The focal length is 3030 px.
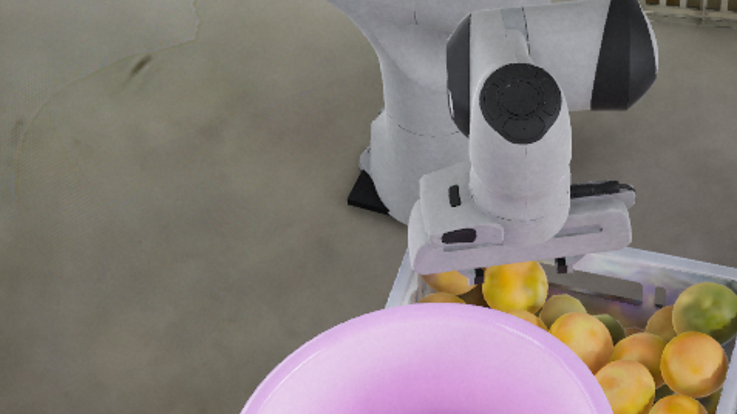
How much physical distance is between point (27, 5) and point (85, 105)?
18.2 cm

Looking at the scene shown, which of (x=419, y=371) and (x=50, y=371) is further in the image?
(x=50, y=371)

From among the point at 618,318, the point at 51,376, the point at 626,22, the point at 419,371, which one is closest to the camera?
the point at 626,22

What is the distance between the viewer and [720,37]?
3518 millimetres

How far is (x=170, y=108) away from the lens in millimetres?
3488

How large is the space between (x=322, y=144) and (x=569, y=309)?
555 mm

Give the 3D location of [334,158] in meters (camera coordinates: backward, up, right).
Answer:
(-3.428, 0.055, -0.038)

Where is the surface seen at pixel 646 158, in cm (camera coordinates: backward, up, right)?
(-340.5, 5.5, 31.3)

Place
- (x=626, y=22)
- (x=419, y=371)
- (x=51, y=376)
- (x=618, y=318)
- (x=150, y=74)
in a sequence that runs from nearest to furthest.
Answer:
(x=626, y=22), (x=419, y=371), (x=618, y=318), (x=51, y=376), (x=150, y=74)

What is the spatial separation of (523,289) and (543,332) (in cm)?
23.8

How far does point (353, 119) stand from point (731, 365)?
739 millimetres

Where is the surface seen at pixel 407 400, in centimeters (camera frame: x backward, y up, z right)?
(-281.3, -18.0, 3.6)

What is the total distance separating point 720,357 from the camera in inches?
113.43

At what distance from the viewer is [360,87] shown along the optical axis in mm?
3495

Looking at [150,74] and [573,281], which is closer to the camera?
[573,281]

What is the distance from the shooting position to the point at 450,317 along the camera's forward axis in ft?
9.033

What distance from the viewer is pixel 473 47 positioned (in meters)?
2.610

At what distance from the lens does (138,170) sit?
11.253 feet

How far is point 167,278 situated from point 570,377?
75.3cm

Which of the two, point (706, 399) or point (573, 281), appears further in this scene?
point (573, 281)

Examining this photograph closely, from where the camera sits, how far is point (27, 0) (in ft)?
11.845

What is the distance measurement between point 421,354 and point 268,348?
49.2 cm

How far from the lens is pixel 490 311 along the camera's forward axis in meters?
2.746
